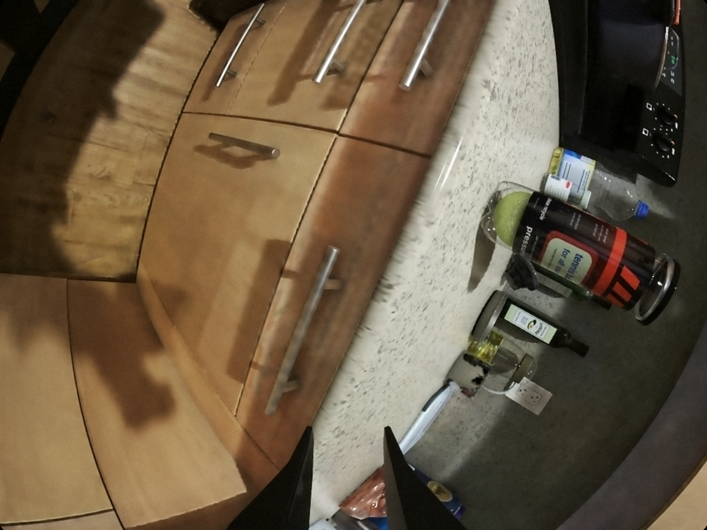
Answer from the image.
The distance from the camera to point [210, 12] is 57 cm.
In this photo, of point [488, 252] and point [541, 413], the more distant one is point [541, 413].
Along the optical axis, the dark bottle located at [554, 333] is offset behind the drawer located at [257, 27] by 11 cm.
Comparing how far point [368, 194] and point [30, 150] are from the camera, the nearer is point [368, 194].
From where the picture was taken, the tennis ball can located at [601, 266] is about 21 cm away.
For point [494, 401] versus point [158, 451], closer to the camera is point [158, 451].
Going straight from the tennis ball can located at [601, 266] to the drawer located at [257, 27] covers 70 cm.
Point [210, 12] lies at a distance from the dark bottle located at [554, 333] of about 122 cm.
